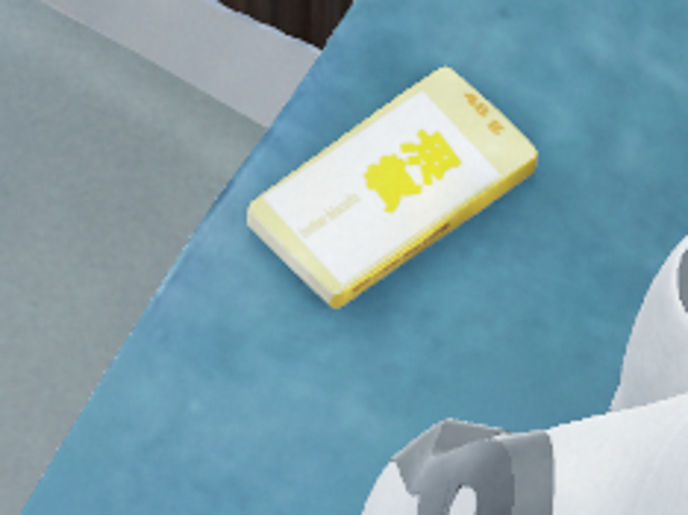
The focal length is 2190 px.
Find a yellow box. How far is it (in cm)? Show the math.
Location: (433, 183)
Endpoints: (285, 263), (497, 112)
Size in pixels = sqrt((497 - 285)^2 + (263 - 112)^2) = 260 px
Real size: about 15.1 cm
Depth = focal length * real size / size in pixels = 2190 * 15.1 / 260 = 127.2 cm
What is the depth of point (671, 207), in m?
1.21
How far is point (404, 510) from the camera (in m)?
0.72
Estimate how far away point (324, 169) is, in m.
1.22
